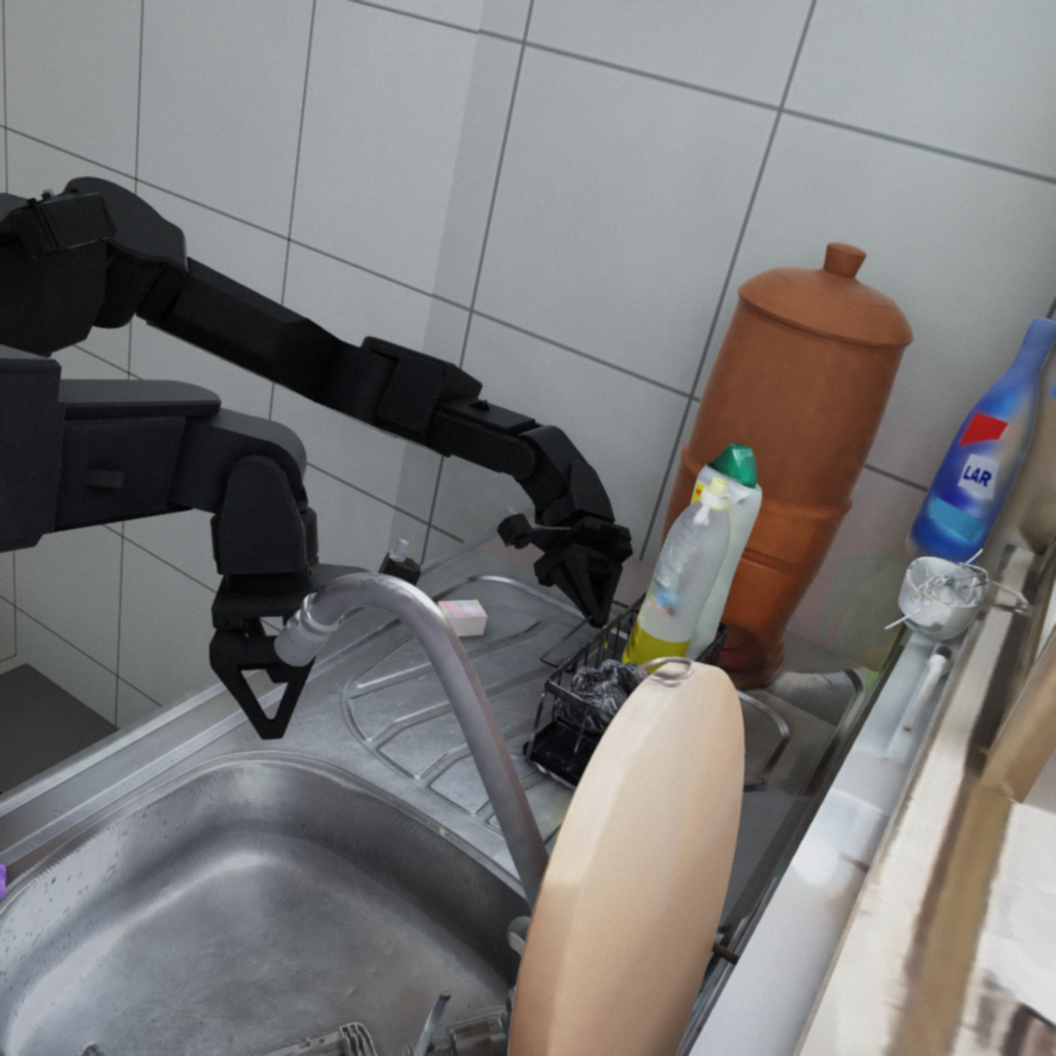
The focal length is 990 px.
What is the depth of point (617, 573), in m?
1.083
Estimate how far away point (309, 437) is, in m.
1.580
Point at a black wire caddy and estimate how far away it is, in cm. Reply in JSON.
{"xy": [547, 751], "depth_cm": 94.3}
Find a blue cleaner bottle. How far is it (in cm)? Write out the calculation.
Pixel: (941, 530)
Edge pixels: (959, 428), (1023, 458)
Size in pixels = sqrt((1023 - 959)^2 + (458 - 428)^2) = 71 px
Actual size: about 5.9 cm
Distance = focal length * actual size / size in pixels = 990 * 5.9 / 71 = 82.3 cm
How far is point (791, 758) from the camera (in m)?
1.017
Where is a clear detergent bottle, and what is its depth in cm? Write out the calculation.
Pixel: (669, 598)
Edge pixels: (652, 577), (707, 599)
Size in pixels = sqrt((707 - 652)^2 + (599 - 577)^2) = 59 px
Actual size: about 5.5 cm
Distance = focal length * actual size / size in pixels = 990 * 5.5 / 59 = 92.3 cm
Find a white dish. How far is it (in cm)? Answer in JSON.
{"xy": [924, 597], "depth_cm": 78.8}
